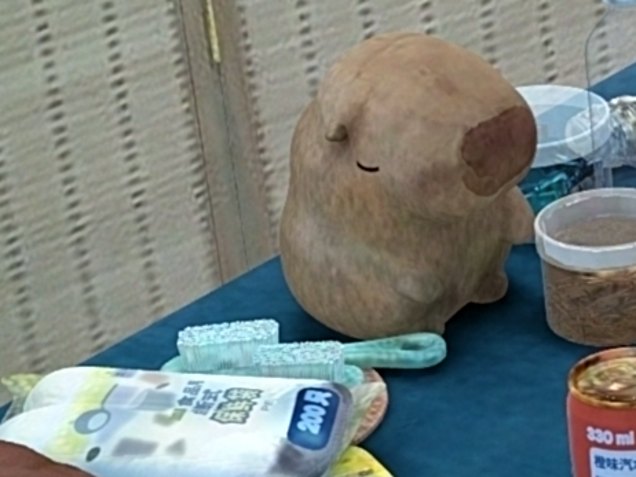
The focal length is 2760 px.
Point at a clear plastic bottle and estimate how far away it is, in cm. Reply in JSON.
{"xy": [621, 43], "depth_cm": 164.3}
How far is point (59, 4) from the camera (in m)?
2.15
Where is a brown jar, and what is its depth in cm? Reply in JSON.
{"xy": [628, 312], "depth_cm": 158.1}
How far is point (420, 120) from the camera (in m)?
1.54
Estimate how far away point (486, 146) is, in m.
1.54
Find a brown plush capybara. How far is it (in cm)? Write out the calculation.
Location: (432, 231)
Endpoints: (289, 183), (520, 190)
Apparent size = √((520 - 289)² + (190 - 183)²) = 231 px
Actual size ≈ 13.9 cm
Distance = focal length × actual size / apparent size = 2760 × 13.9 / 231 = 166.1 cm
